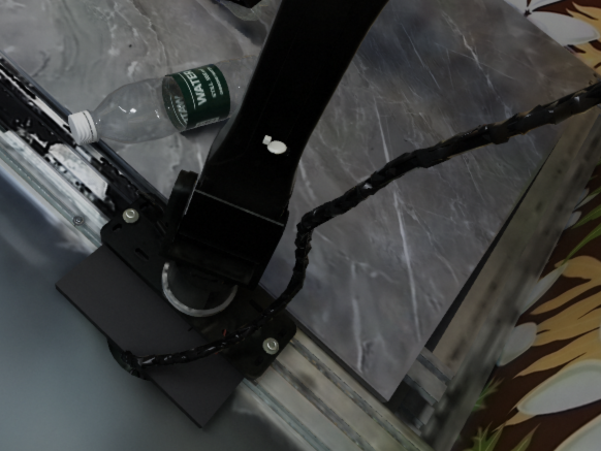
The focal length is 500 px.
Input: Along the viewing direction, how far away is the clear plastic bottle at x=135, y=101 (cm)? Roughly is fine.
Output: ~48 centimetres
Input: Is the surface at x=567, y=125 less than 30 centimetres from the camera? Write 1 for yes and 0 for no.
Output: 0
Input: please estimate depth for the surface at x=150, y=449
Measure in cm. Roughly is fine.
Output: ~40 centimetres
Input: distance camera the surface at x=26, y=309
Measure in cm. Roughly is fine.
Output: ~41 centimetres
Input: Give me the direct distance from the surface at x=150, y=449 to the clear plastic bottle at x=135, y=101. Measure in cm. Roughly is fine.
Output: ~32 centimetres
